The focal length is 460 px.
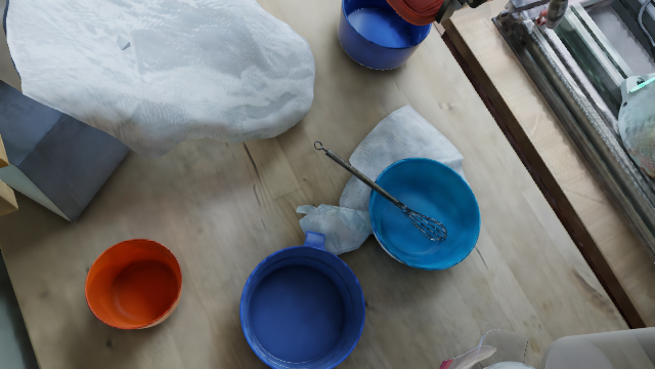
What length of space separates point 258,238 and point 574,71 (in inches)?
19.02

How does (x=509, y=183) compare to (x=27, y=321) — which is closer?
(x=27, y=321)

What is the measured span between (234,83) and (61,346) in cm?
27.0

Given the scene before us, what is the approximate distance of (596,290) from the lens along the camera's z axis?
19.94 inches

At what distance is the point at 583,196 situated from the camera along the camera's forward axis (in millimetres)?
607

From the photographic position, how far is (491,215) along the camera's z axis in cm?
51.5

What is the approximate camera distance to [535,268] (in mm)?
502

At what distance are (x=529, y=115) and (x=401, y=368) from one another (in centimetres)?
39.6

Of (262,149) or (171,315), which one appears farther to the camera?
(262,149)

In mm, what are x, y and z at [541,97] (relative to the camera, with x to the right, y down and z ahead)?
(304, -123, 652)

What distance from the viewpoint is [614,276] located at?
576 mm

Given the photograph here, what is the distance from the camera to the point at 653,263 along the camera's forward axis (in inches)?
23.32

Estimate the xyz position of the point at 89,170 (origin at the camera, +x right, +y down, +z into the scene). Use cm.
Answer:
(-20.8, -1.2, 40.3)

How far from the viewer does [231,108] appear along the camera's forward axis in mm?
415

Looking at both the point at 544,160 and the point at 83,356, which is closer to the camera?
the point at 83,356

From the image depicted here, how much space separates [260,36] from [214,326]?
27.3 centimetres

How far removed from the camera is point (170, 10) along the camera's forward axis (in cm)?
40.0
